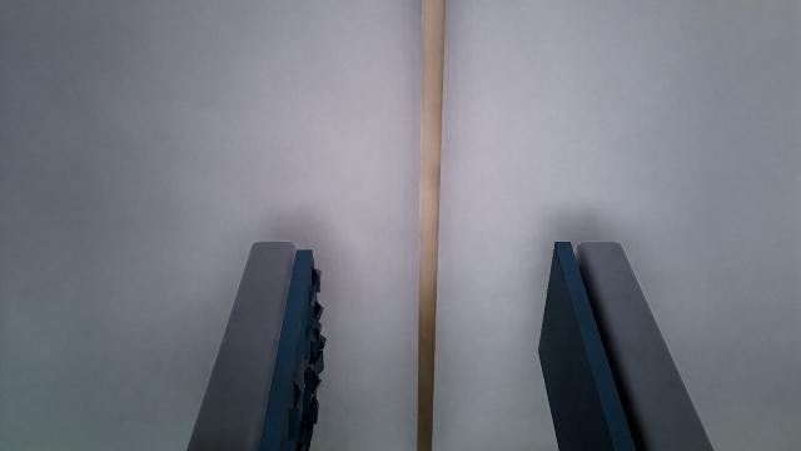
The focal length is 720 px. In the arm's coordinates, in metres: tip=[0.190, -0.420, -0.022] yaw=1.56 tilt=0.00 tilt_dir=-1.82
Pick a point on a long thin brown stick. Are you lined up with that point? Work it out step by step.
Long thin brown stick: at (427, 307)
Where the gripper would land: (432, 248)
Error right in the picture ≈ 0.000 m
Error up in the picture ≈ -0.011 m
Picture right, in the arm's axes = (cos(yaw), sin(yaw)) = (cos(1.56), sin(1.56)) = (0.011, 1.000)
Picture up, in the arm's axes = (-sin(yaw), cos(yaw)) = (-1.000, 0.011)
Move = error right × picture right + error up × picture up = 0.000 × (0.011, 1.000) + (-0.011) × (-1.000, 0.011) = (0.011, 0.000) m
Goal = tip + move = (0.190, -0.420) + (0.011, 0.000) = (0.201, -0.420) m
Length of the move = √(0.011² + 0.000²) = 0.011 m
Lined up (within 0.02 m)? 0.011 < 0.02, so yes
